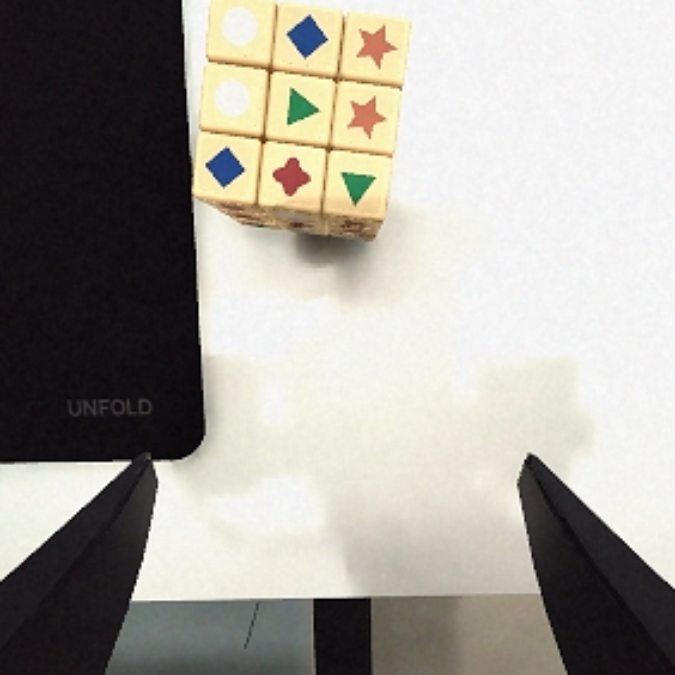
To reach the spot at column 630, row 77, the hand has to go right.
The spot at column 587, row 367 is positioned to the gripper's right.
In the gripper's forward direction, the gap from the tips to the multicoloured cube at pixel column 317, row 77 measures 3.0 inches.
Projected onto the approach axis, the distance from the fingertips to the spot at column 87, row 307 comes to 3.5 inches.
